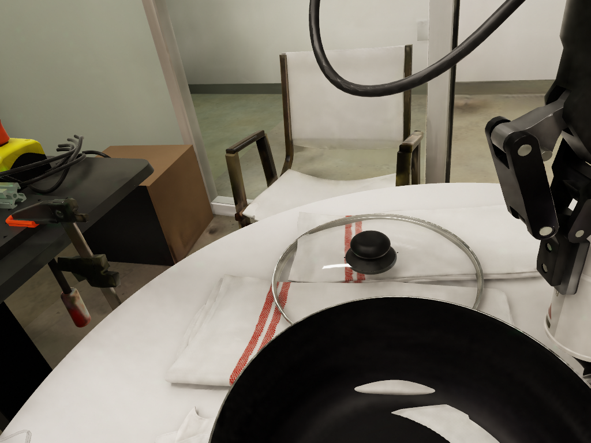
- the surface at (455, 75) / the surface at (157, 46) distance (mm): 1110
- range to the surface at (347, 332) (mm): 371
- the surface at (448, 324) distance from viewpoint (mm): 351
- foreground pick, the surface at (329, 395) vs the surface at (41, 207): surface at (329, 395)
